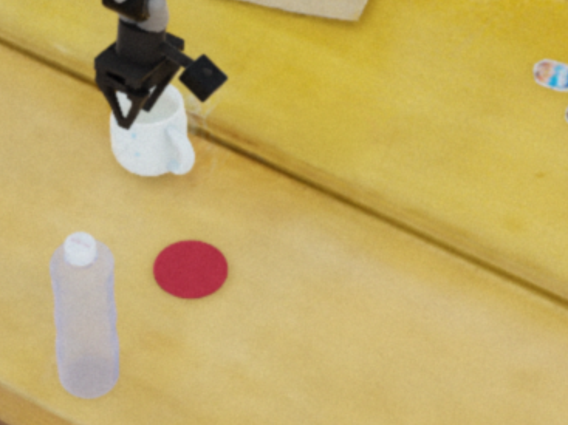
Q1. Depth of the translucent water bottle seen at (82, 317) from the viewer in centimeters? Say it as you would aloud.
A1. two hundred nine centimetres

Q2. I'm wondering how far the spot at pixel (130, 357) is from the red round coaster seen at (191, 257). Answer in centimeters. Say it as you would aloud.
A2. sixteen centimetres

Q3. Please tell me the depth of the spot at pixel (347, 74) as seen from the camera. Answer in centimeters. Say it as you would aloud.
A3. two hundred forty-nine centimetres

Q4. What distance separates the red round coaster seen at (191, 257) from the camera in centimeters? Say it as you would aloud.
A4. two hundred thirty-five centimetres

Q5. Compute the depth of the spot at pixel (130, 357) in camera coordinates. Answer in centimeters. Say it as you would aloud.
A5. two hundred twenty-five centimetres

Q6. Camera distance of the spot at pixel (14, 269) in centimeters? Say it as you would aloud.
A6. two hundred thirty-three centimetres

